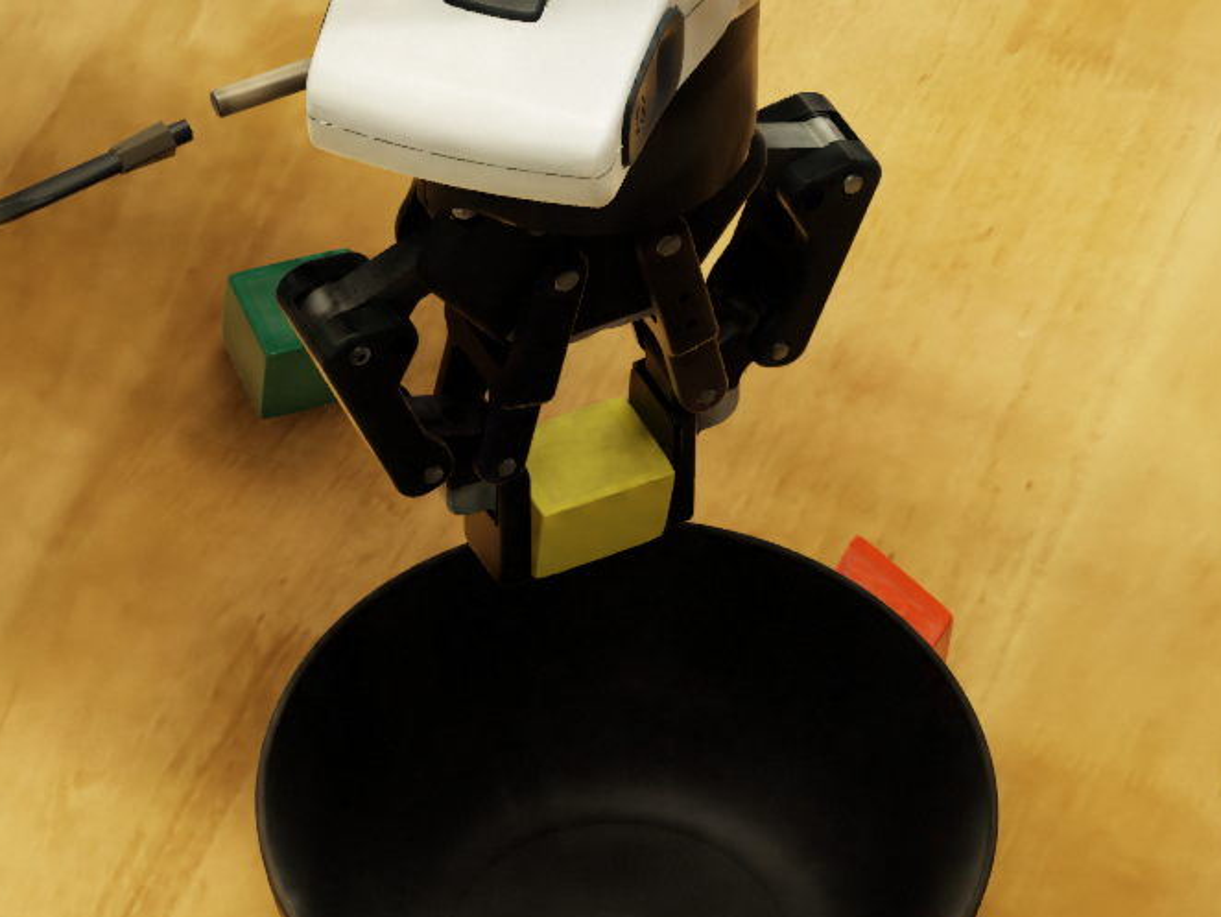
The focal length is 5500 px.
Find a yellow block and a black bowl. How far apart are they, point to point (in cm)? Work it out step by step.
Yellow block: at (607, 471), depth ~ 125.3 cm
Black bowl: at (727, 840), depth ~ 133.8 cm
Difference across the image ~ 9.1 cm
Depth difference = 133.8 - 125.3 = 8.5 cm
Distance = sqrt(difference across the image**2 + depth difference**2) = sqrt(9.1**2 + 8.5**2) = 12.5 cm
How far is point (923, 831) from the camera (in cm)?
130.7
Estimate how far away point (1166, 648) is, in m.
1.39
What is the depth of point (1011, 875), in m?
1.34
